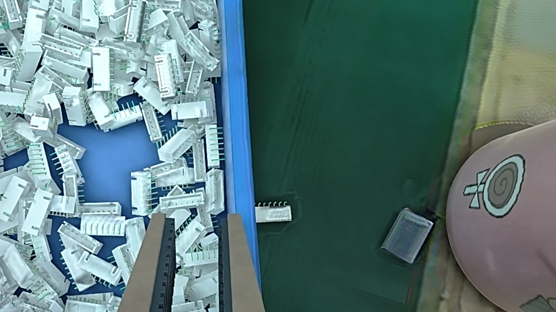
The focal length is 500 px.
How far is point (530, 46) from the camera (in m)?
0.266
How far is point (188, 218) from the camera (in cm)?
24.2
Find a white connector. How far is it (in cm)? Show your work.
Pixel: (168, 93)
Endpoints: (164, 54), (172, 100)
Span in the image = √((172 - 164)² + (100 - 54)²) = 47 px
Physical span ≈ 2.1 cm
Distance from the camera = focal length × physical span / span in the image = 500 × 2.1 / 47 = 22.3 cm
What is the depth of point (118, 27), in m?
0.226
